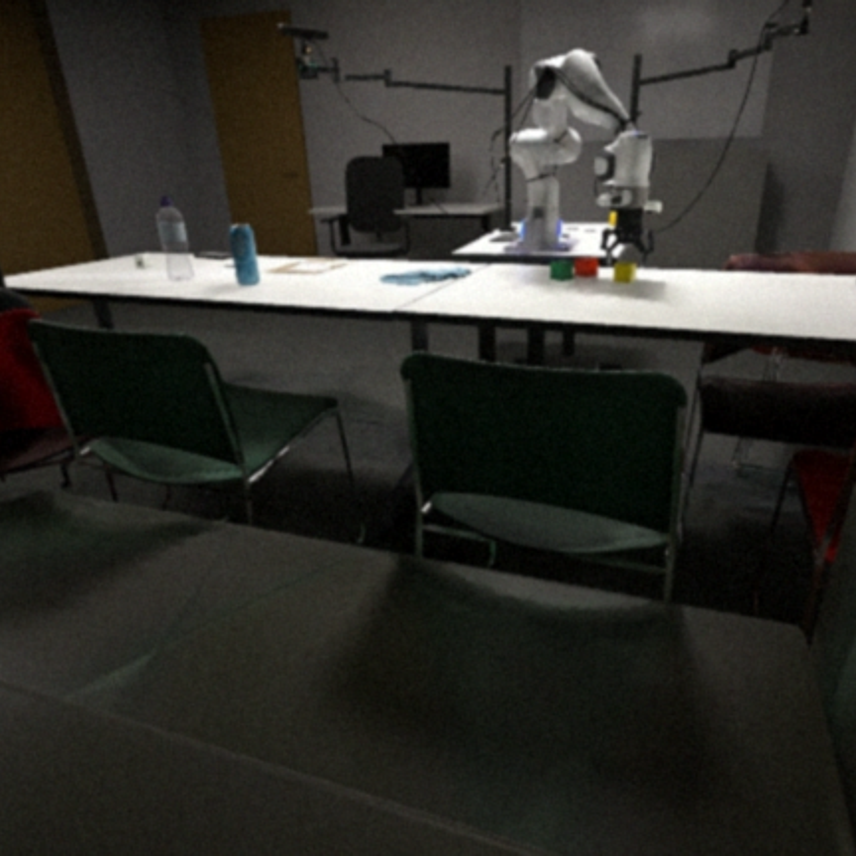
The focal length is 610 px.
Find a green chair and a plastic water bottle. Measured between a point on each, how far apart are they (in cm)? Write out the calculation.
Green chair: at (191, 415), depth: about 124.4 cm
Plastic water bottle: at (177, 246), depth: about 183.3 cm
Difference in the image plane: about 60.2 cm
Depth difference = 183.3 - 124.4 = 58.9 cm
Distance = sqrt(difference in the image plane^2 + depth difference^2) = sqrt(60.2^2 + 58.9^2) = 84.2 cm
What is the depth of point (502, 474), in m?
1.051
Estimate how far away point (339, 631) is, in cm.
94.8
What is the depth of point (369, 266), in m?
2.086
